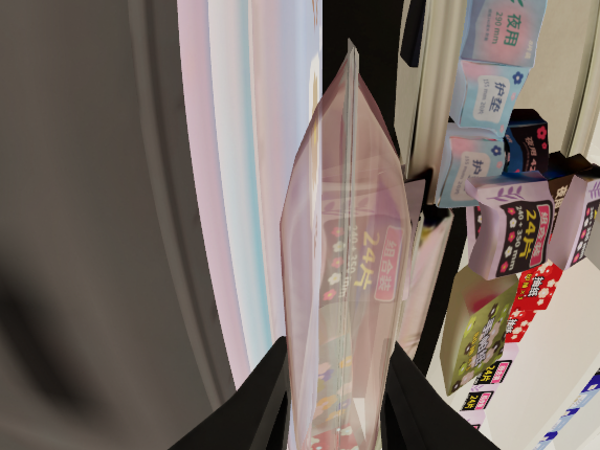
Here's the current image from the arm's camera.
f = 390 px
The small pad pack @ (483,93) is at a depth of 46.8 cm.
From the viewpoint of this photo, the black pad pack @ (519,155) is 51.8 cm away.
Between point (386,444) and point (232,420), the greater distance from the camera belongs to point (386,444).
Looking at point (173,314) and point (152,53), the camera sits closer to point (152,53).
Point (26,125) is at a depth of 9.0 cm.
